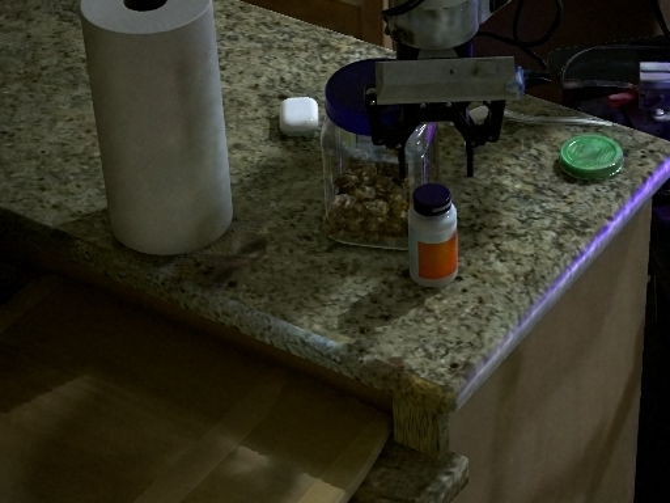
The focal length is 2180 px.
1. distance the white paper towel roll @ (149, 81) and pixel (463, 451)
Approx. 0.51 m.
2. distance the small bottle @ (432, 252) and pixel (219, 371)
Approx. 0.27 m.
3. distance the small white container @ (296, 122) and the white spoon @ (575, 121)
Approx. 0.32 m.
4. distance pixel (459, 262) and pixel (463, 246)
Approx. 0.03 m.
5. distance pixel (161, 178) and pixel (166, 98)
Approx. 0.10 m.
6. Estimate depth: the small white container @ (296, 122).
Approx. 2.51 m.
